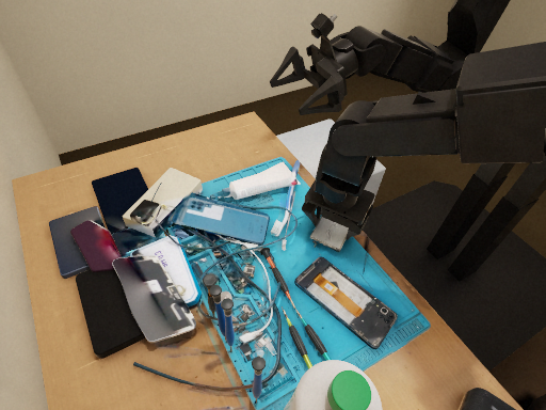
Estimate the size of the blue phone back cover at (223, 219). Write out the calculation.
True size ~ 15.3 cm
Opposite edges: (183, 209), (265, 231)
Size in pixels = sqrt((265 - 183)**2 + (231 - 209)**2) = 85 px
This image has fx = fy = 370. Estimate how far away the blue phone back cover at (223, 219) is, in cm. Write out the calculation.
Depth = focal length * true size / size in pixels = 370 * 15.3 / 85 = 66.6 cm
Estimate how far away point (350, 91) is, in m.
2.381
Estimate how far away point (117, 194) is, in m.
0.721
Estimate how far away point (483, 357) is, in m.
1.015
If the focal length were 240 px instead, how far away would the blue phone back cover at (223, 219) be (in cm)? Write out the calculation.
Depth = focal length * true size / size in pixels = 240 * 15.3 / 85 = 43.2 cm
